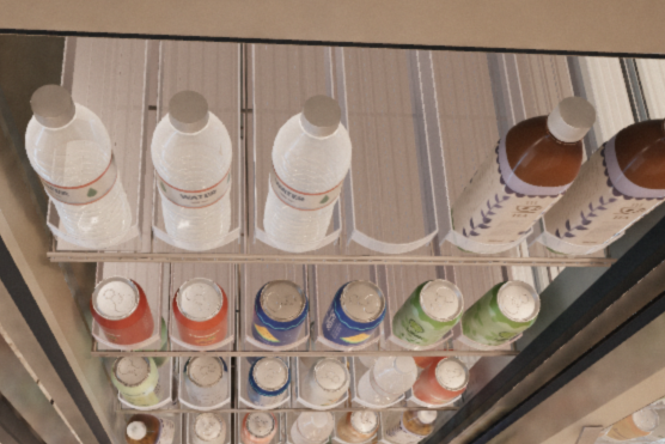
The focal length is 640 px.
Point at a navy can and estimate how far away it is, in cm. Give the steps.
Location: (291, 302)
Edge pixels: (253, 308), (306, 316)
Size in the image = √((306 - 253)² + (316 - 308)²) = 54 px
Real size ≈ 6.3 cm
Depth = focal length · real size / size in the image = 640 · 6.3 / 54 = 74.7 cm
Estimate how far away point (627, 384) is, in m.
0.725
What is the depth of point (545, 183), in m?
0.522
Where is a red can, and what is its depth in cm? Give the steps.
Location: (119, 298)
Edge pixels: (94, 319), (148, 301)
Size in the image = √((148 - 94)² + (319 - 301)²) = 57 px
Real size ≈ 6.5 cm
Depth = focal length · real size / size in the image = 640 · 6.5 / 57 = 73.0 cm
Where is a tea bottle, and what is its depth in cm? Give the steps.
Location: (620, 187)
Edge pixels: (606, 141), (657, 205)
Size in the image = √((657 - 606)² + (205 - 141)²) = 82 px
Real size ≈ 7.2 cm
Depth = focal length · real size / size in the image = 640 · 7.2 / 82 = 56.2 cm
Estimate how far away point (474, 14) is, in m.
0.270
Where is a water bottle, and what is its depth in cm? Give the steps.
Location: (62, 143)
Edge pixels: (38, 176), (111, 147)
Size in the image = √((111 - 38)² + (176 - 147)²) = 79 px
Real size ≈ 6.3 cm
Depth = focal length · real size / size in the image = 640 · 6.3 / 79 = 51.0 cm
